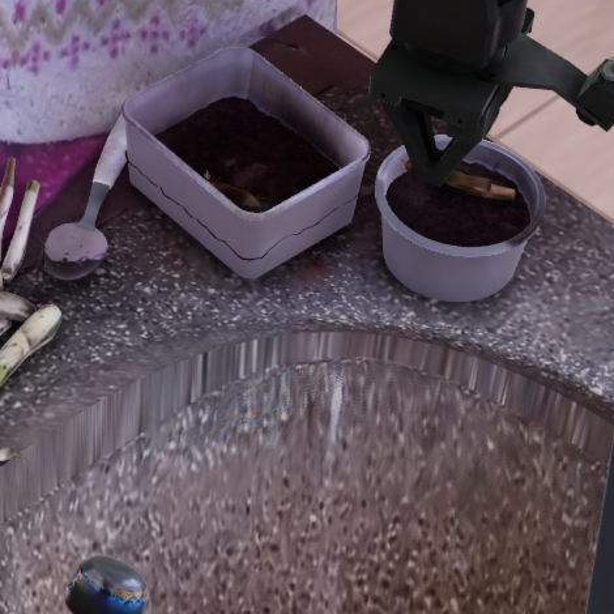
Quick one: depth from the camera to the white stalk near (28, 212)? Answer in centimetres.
131 centimeters
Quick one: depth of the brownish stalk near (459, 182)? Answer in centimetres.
129 centimeters
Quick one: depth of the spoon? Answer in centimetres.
131 centimeters
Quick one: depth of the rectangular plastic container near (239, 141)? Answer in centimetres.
135 centimeters
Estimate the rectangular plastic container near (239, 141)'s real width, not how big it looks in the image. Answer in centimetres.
14 centimeters
